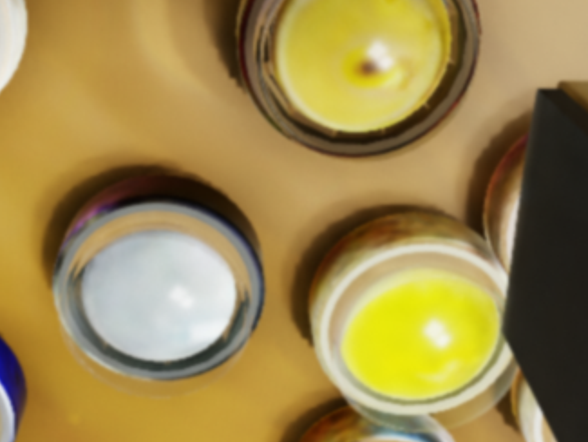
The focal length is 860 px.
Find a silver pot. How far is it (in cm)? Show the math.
Location: (114, 316)
Endpoints: (67, 274), (249, 335)
Span in pixels = √((249 - 67)² + (335 - 274)²) = 192 px
Physical span ≈ 3.3 cm
Distance from the camera = focal length × physical span / span in pixels = 860 × 3.3 / 192 = 14.8 cm
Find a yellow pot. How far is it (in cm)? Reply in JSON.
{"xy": [388, 49], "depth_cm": 12.9}
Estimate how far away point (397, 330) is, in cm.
14.9
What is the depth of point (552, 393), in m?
0.068
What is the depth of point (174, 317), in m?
0.147
